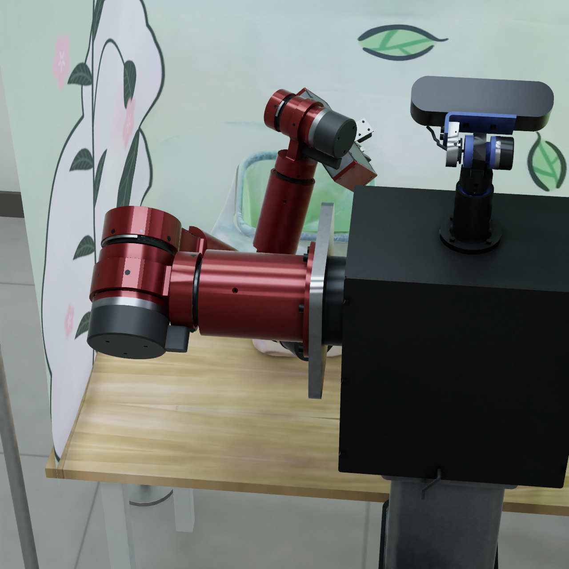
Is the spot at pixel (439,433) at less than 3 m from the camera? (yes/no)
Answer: yes
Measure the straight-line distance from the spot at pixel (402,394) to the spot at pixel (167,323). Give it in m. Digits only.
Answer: 0.30
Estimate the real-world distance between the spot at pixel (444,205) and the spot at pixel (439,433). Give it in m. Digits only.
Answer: 0.28
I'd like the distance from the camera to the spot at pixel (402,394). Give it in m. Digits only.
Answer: 1.68
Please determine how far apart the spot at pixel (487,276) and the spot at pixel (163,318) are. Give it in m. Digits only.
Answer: 0.40
